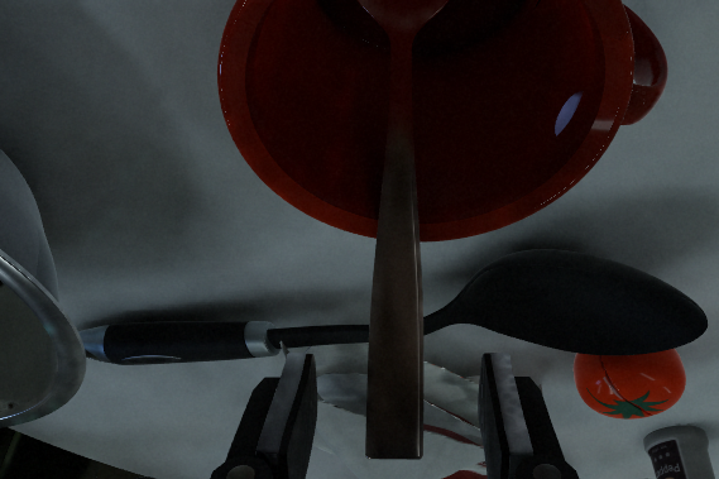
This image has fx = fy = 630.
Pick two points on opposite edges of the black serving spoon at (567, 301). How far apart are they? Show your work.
Actual span ≈ 10.8 cm
Edge pixels: (462, 289), (706, 317)
Span in pixels = √((706 − 462)² + (317 − 289)²) = 246 px
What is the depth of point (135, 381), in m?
0.42
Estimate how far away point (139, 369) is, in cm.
40.4
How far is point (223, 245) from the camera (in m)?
0.31
